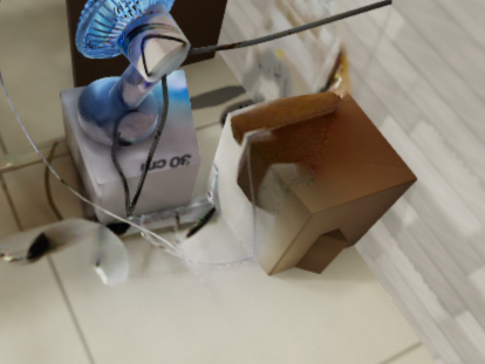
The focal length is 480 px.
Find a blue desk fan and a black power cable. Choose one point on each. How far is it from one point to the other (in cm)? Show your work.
Blue desk fan: pixel (142, 38), depth ≈ 68.4 cm
Black power cable: pixel (257, 40), depth ≈ 71.1 cm
Offset across the image ≈ 16.7 cm
Depth offset = 71.1 - 68.4 = 2.7 cm
Distance = √(offset across the image² + depth offset²) = √(16.7² + 2.7²) = 16.9 cm
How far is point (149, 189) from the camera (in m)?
0.884
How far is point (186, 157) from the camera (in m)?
0.866
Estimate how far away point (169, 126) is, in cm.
89.4
